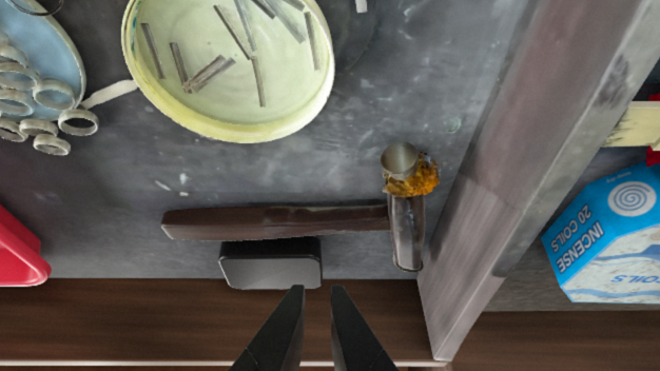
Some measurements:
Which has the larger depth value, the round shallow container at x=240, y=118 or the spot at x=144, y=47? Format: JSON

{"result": "round shallow container at x=240, y=118"}

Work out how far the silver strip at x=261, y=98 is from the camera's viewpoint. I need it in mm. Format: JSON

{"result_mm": 240}

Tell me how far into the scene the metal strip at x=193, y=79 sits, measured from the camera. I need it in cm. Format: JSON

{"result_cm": 22.8}

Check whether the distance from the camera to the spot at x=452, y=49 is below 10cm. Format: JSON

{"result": false}

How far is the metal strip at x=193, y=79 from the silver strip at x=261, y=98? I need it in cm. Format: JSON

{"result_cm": 4.0}

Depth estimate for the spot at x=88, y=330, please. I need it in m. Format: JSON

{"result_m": 0.395}

